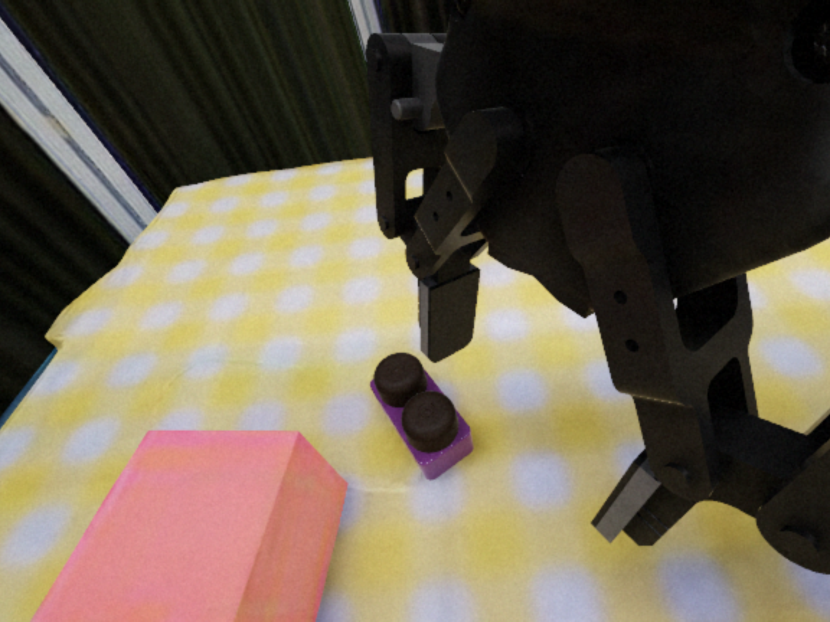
Input: How long is the small purple brick physically?
A: 4 centimetres B: 7 centimetres
Output: B
Input: distance from camera to the small purple brick?
A: 11 centimetres B: 19 centimetres
Output: B
